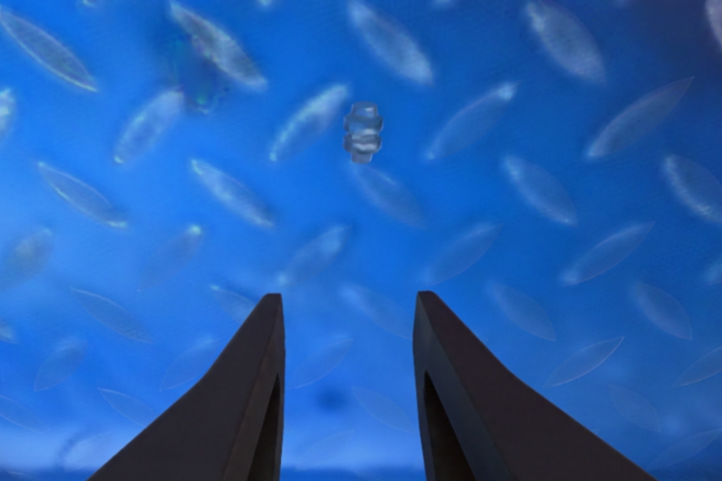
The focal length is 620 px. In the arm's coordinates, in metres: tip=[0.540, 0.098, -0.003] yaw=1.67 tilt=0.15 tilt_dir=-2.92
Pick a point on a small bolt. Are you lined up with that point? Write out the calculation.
Small bolt: pixel (363, 114)
Spot straight below the gripper: (345, 173)
Error right in the image: about 0.005 m
Error up in the image: about 0.020 m
Image right, in the arm's axes = (cos(yaw), sin(yaw)) = (cos(1.67), sin(1.67)) = (-0.099, 0.995)
Image up, in the arm's axes = (-sin(yaw), cos(yaw)) = (-0.995, -0.099)
Move = error right * image right + error up * image up = 0.005 * (-0.099, 0.995) + 0.020 * (-0.995, -0.099) = (-0.020, 0.003) m
Goal = tip + move = (0.540, 0.098) + (-0.020, 0.003) = (0.520, 0.101) m
Distance to move = sqrt((-0.020)^2 + 0.003^2) = 0.02022 m
Lined up (within 0.02 m)? 0.02022 >= 0.02, so no
